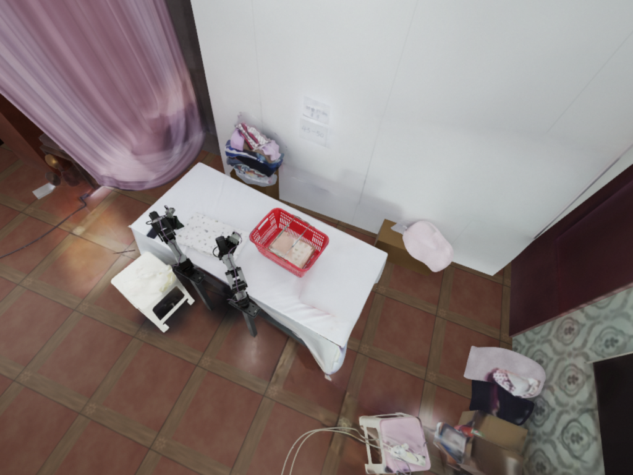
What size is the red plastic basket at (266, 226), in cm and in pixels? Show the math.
Actual span ≈ 49.0 cm
Edges: (260, 221), (316, 260)
Apparent span = √((316 − 260)² + (260 − 221)²) = 68 px
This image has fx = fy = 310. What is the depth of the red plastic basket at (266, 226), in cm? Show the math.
Depth = focal length × actual span / apparent span = 310 × 49.0 / 68 = 223.4 cm
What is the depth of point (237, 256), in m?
2.276
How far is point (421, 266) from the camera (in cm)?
305.9
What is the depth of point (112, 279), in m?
2.331
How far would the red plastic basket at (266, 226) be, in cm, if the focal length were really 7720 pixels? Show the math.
Depth = focal length × actual span / apparent span = 7720 × 49.0 / 68 = 5562.9 cm
